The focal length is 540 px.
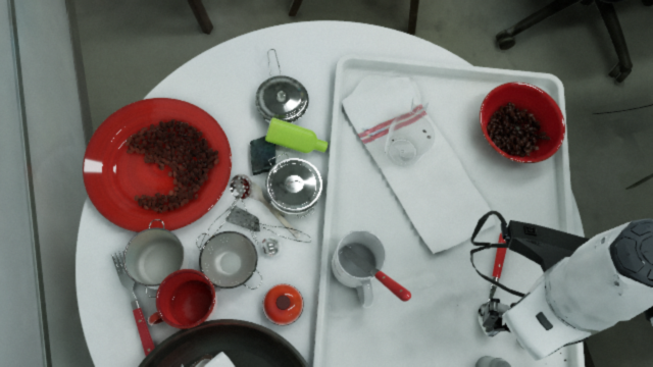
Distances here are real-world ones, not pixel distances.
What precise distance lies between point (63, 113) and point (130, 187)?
68.6 centimetres

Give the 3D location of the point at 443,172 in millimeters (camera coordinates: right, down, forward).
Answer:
(218, -20, 1003)

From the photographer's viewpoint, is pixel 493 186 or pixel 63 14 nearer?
pixel 493 186

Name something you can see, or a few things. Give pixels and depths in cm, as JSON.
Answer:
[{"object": "red plate", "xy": [130, 172], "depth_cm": 97.3}, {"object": "red handled utensil", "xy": [398, 291], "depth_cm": 77.4}, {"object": "red bowl", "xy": [552, 125], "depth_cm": 101.8}, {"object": "red handled fork", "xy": [146, 336], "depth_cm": 87.7}, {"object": "clear cup", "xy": [417, 129], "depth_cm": 98.8}]

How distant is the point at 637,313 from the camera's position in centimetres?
53.7

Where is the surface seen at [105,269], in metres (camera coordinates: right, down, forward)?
(-0.377, 0.147, 0.918)

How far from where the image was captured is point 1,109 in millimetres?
1078

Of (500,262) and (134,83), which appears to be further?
(134,83)

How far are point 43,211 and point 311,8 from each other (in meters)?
1.20

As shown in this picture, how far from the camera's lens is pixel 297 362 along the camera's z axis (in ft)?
2.81

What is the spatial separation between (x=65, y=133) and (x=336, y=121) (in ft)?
2.87

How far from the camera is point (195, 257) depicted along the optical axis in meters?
0.94

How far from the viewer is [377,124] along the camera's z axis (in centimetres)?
102.7

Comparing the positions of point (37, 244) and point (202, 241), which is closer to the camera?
point (202, 241)

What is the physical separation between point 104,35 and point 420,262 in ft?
4.86

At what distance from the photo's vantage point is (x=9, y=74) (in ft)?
3.81

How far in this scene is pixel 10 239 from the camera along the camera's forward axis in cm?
98.7

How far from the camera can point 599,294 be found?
0.54m
